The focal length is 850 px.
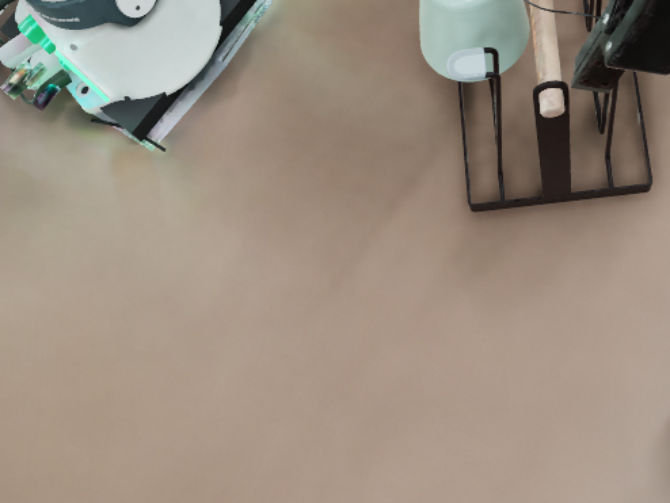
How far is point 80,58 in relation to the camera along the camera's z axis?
0.696 meters

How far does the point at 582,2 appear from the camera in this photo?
70.0 centimetres

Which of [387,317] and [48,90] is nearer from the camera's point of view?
[387,317]

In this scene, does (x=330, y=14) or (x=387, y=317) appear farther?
(x=330, y=14)

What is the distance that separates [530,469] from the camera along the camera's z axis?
1.987ft

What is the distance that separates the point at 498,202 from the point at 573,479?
0.669ft

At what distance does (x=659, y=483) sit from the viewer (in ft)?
1.918

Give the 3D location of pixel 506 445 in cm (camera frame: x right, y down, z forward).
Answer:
(12.0, 13.7, 61.5)

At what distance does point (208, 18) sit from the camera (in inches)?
29.01

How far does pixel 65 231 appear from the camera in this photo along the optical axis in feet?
2.501

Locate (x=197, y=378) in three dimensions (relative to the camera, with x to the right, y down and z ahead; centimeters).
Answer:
(-11.2, 10.4, 68.7)

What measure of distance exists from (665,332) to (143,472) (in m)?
0.405

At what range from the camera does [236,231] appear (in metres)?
0.717

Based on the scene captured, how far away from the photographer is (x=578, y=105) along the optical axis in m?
0.676

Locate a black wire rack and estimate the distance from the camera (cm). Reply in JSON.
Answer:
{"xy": [465, 69], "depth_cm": 53.6}

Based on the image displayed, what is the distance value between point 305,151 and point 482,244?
16.9 cm

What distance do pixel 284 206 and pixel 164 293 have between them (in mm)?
126
